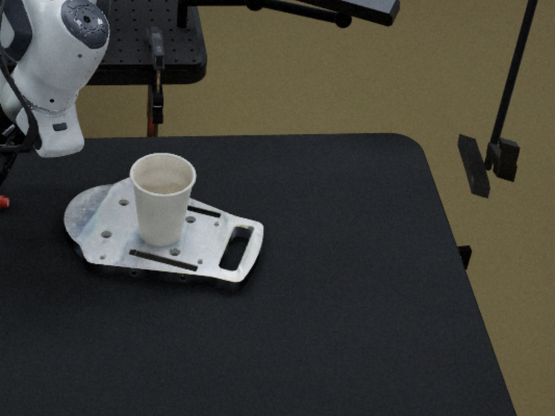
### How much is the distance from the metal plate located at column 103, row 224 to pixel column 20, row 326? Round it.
0.2 m

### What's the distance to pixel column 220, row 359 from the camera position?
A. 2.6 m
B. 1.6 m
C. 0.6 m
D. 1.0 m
B

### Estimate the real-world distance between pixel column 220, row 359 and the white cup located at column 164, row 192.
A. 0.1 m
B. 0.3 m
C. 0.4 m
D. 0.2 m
B

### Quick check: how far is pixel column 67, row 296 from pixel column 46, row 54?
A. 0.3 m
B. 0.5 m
A

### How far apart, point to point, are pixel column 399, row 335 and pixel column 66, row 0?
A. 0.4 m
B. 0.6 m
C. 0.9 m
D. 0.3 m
B

